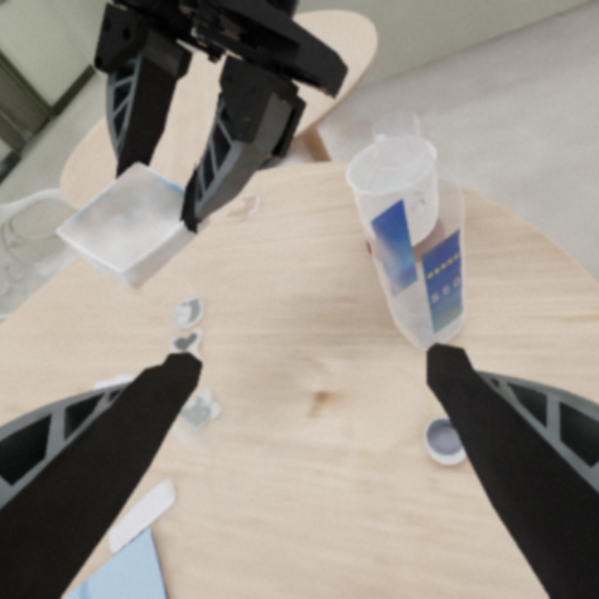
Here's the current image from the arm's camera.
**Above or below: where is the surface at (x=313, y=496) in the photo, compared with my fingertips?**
below

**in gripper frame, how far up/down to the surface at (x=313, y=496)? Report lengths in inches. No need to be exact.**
down by 8

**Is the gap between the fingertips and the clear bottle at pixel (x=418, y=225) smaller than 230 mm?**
yes

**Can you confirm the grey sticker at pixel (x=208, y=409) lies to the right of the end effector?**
no

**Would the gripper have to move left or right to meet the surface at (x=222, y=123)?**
left

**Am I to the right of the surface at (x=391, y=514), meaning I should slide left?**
no

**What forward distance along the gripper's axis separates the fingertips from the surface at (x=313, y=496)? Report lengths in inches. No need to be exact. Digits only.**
6

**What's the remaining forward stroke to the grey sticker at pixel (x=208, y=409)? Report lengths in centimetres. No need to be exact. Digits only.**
24

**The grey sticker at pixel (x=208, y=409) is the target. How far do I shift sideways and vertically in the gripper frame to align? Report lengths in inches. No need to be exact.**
left by 4; down by 7

